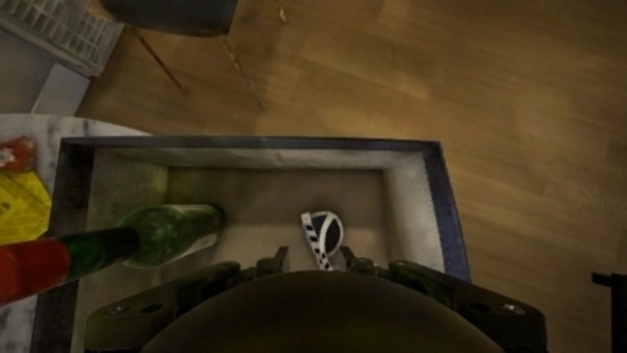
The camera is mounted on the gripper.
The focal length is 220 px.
- In this picture, how far from the camera is the white framed glasses located at x=317, y=227?
A. 40.0 inches
B. 10.0 inches
C. 25.2 inches
D. 15.9 inches
- B
- Can you estimate how far the sweet located at x=22, y=156 is from the green bottle located at x=153, y=237?
A. 22.6 inches
B. 2.3 inches
C. 10.6 inches
D. 5.0 inches
- C
- The green bottle located at x=153, y=237 vs the sweet located at x=22, y=156: is the first one farther from the camera?
A. Yes
B. No
- B
- What's the distance from my viewpoint to the yellow pouch located at x=25, y=179?
A. 5.8 inches
B. 10.5 inches
C. 33.9 inches
D. 18.9 inches
- B
- Compare the depth of the spot at x=230, y=276 and the dark grey chair located at x=147, y=17. Which is farther?
A. the spot at x=230, y=276
B. the dark grey chair located at x=147, y=17
- B
- Okay, the spot at x=436, y=273 versus the spot at x=551, y=125: which one's closer to the camera?
A. the spot at x=551, y=125
B. the spot at x=436, y=273
- B
- is the spot at x=279, y=232 nearer to camera compared to the spot at x=184, y=112
A. Yes
B. No
- A
